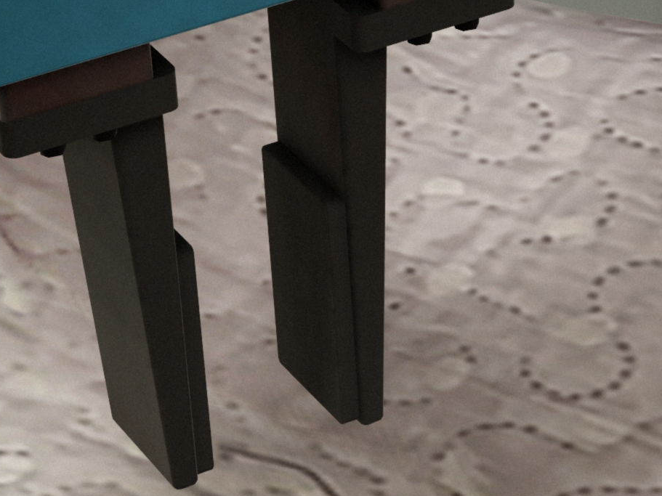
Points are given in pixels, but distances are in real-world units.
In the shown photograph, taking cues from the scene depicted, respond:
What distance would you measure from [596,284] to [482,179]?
0.039 metres

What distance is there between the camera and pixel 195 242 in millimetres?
676

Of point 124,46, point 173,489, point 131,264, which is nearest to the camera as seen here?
point 124,46

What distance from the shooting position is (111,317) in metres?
0.547

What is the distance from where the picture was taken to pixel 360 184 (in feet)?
1.770

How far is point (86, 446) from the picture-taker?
63.0cm

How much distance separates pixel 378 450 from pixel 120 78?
0.482 ft

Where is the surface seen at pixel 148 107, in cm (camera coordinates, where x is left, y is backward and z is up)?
(2.6, -50.6, 2.0)

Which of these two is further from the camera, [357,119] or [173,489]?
[173,489]

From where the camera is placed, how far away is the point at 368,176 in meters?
0.540

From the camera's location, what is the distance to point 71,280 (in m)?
0.668

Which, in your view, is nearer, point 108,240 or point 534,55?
point 108,240

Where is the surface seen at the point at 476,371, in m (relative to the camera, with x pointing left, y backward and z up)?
(-0.026, -0.646, -0.022)

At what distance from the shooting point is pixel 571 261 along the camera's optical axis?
2.190 feet

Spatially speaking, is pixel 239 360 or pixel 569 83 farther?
pixel 569 83

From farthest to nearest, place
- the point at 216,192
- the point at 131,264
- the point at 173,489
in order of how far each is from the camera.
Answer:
the point at 216,192
the point at 173,489
the point at 131,264

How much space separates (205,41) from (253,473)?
12.6cm

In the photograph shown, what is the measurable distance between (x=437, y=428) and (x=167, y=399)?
0.342 ft

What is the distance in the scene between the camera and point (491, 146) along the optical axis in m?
0.695

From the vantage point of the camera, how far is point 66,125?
0.501 metres

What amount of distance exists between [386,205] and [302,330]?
12.3cm

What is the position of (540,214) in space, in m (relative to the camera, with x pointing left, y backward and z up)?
(-0.040, -0.678, 0.006)

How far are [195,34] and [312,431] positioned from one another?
0.388 ft
